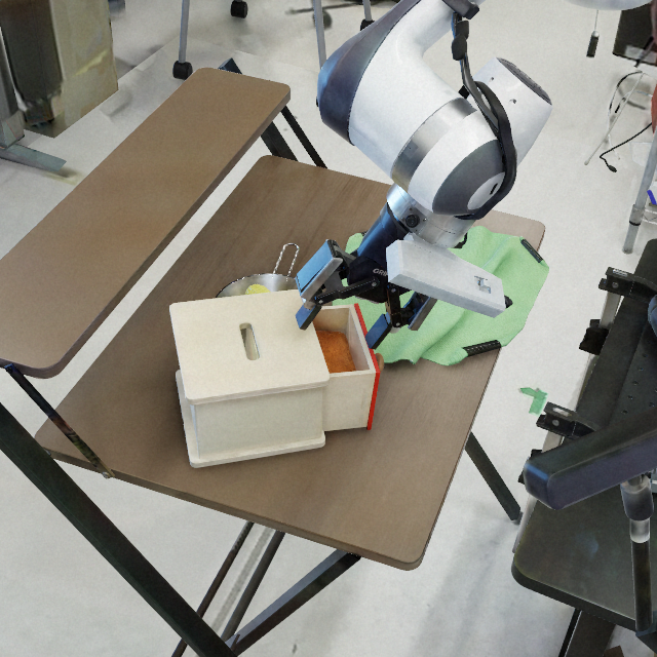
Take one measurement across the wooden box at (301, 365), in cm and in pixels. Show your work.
Physical span ≈ 22.2 cm
Endpoints: (177, 386), (380, 353)
Span in the image = √((380 - 177)² + (386 - 353)²) = 206 px
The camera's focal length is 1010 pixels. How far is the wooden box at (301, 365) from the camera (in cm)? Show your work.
Distance = focal length × physical span / span in the image = 1010 × 22.2 / 206 = 108.8 cm
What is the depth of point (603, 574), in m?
0.980
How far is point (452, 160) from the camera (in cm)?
84.6
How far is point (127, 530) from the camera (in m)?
1.863
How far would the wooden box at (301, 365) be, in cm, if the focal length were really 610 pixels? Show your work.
Distance = focal length × physical span / span in the image = 610 × 22.2 / 206 = 65.7 cm
